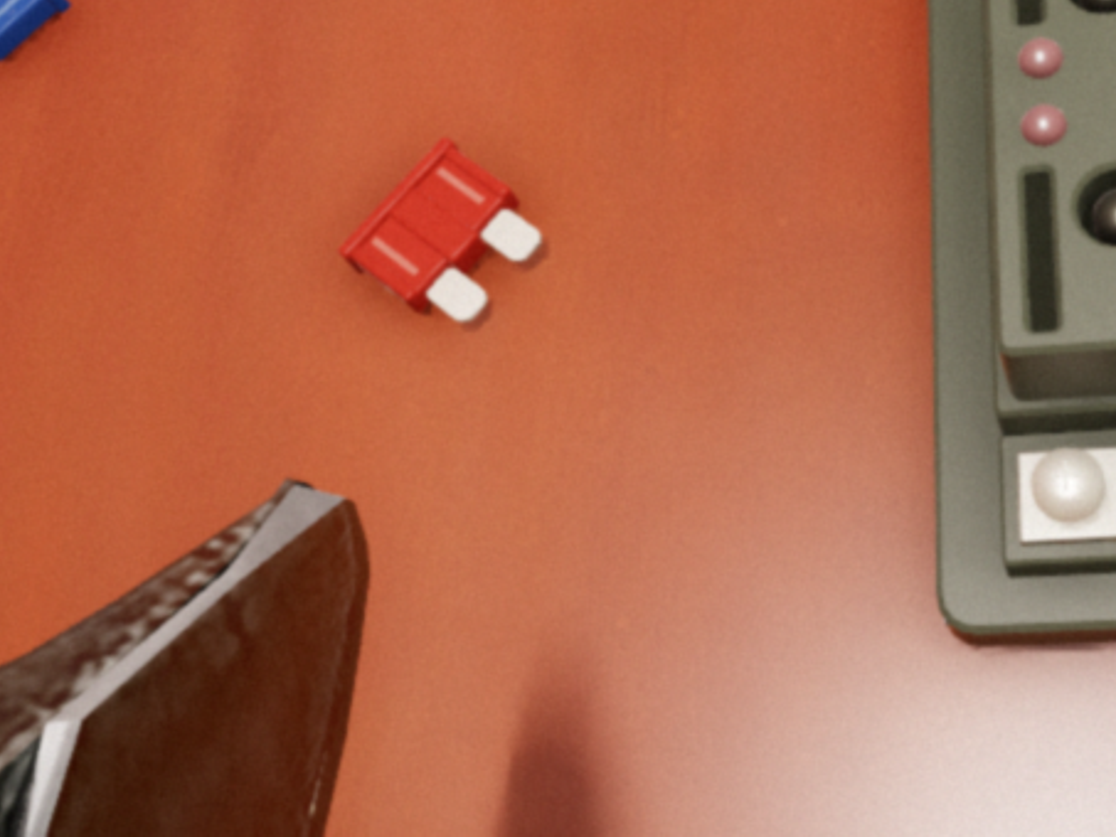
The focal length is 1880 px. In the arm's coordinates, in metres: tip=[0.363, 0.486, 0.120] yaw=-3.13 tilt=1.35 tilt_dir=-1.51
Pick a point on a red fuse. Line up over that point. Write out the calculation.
Red fuse: pixel (410, 259)
Spot straight below the gripper: (900, 680)
Gap right in the picture: about -0.057 m
Gap up in the picture: about 0.052 m
Picture right, in the arm's axes = (cos(yaw), sin(yaw)) = (cos(-3.13), sin(-3.13)) = (-1.000, -0.012)
Picture up, in the arm's axes = (-sin(yaw), cos(yaw)) = (0.012, -1.000)
Move = gap right * picture right + gap up * picture up = -0.057 * (-1.000, -0.012) + 0.052 * (0.012, -1.000) = (0.058, -0.051) m
New position = tip + move = (0.363, 0.486) + (0.058, -0.051) = (0.421, 0.435) m
Length of the move = sqrt(0.058^2 + (-0.051)^2) = 0.077 m
Lined up to begin with (within 0.02 m)? 0.077 >= 0.02, so no
